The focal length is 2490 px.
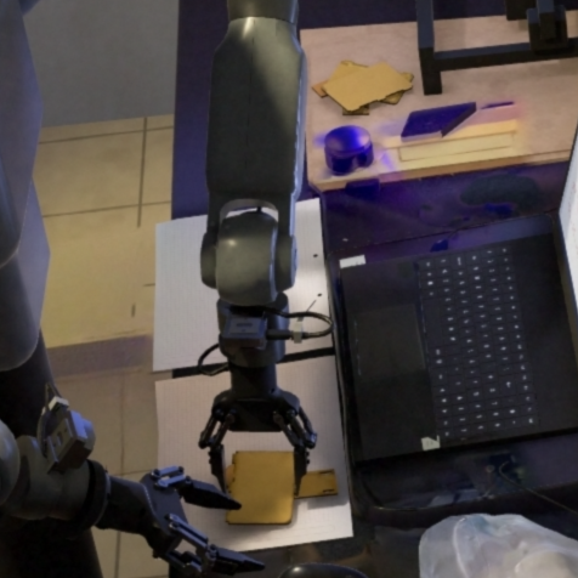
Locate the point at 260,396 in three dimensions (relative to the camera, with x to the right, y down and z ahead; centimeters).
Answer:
(-3.0, 11.3, 261.9)

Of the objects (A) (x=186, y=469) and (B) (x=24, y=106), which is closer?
(B) (x=24, y=106)

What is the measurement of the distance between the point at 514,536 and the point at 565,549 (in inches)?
2.21

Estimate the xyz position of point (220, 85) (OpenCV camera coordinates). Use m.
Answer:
(-0.070, -0.209, 2.555)

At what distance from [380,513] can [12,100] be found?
59.2cm

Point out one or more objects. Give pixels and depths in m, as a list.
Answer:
- black laptop (466,380): 2.781 m
- tan notched panel (357,85): 3.312 m
- dark round jar (343,141): 3.175 m

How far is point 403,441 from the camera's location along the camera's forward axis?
272.1cm

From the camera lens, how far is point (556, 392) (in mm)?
2736

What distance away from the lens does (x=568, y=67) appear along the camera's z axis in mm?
3313

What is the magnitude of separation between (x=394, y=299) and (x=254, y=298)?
0.42m

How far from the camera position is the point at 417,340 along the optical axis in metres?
2.85

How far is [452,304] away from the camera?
9.498 ft

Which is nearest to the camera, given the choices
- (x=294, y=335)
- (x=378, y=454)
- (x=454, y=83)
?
(x=294, y=335)

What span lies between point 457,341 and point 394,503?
256 millimetres

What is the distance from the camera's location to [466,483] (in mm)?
2665

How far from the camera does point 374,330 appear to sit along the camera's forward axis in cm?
288.4

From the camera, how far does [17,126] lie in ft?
8.23

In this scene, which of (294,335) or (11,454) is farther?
(294,335)
